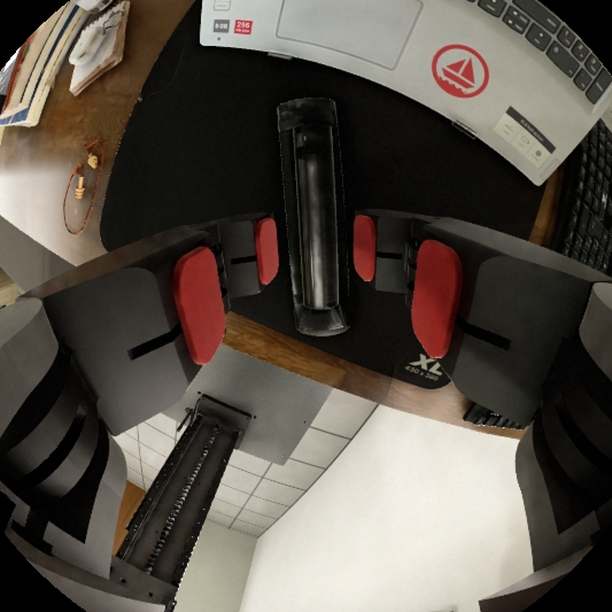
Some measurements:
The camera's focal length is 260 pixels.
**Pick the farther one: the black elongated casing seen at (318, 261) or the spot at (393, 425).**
spot at (393, 425)

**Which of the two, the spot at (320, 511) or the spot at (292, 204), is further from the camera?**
spot at (320, 511)

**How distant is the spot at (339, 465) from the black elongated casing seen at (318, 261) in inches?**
55.1

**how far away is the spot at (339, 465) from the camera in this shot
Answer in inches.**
48.9

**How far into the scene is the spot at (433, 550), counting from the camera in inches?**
15.8

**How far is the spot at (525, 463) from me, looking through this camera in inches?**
1.4

